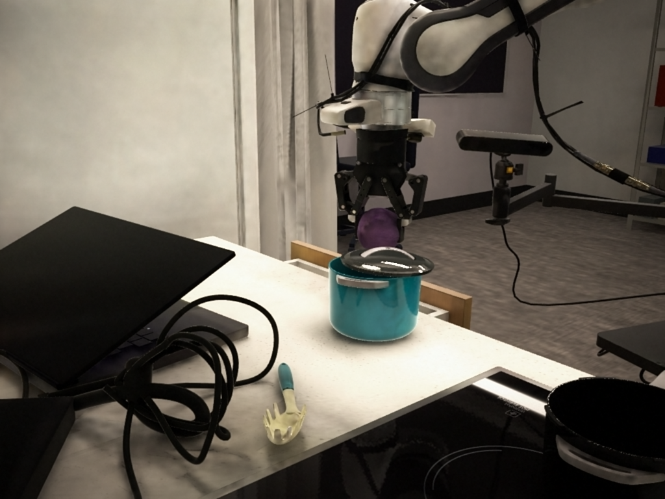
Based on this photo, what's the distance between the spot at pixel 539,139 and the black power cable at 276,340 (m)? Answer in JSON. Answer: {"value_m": 0.771}
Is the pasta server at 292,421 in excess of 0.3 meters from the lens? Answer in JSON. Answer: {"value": true}
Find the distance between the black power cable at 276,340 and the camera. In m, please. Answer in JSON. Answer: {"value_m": 0.680}
